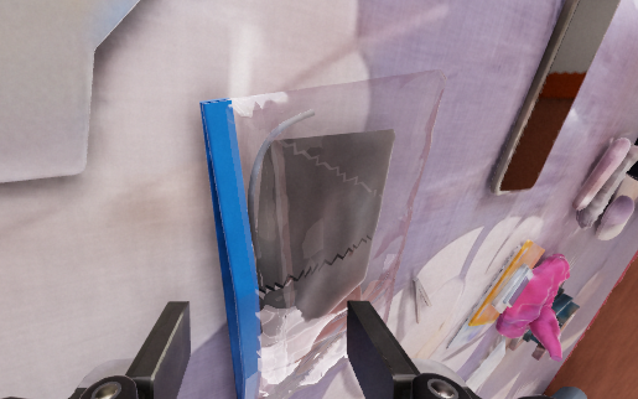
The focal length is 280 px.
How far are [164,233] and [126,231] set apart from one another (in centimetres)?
1.3

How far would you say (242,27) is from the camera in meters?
0.09

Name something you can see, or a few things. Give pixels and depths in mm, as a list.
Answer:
- pink rounded block (594,185): 435 mm
- small white square block (503,291): 415 mm
- clear zippered pouch (276,219): 103 mm
- phone (551,98): 254 mm

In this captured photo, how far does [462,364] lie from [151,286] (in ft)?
1.72

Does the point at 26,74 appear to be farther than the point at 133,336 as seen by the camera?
No

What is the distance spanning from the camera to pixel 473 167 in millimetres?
240

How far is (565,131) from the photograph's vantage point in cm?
32.5

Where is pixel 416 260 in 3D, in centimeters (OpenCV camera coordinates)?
(6.6, 4.4, 25.0)

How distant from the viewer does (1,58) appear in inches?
1.82

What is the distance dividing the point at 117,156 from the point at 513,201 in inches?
13.45

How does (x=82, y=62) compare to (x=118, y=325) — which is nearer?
(x=82, y=62)

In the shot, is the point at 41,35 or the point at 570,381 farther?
the point at 570,381

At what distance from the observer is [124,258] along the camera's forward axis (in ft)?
0.30

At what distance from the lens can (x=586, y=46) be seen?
0.26 m

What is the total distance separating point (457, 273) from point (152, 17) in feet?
1.07

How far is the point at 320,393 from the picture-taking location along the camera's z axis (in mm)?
250

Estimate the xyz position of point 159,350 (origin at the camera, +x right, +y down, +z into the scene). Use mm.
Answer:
(-47, 42, 76)

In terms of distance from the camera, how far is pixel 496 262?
0.38 meters
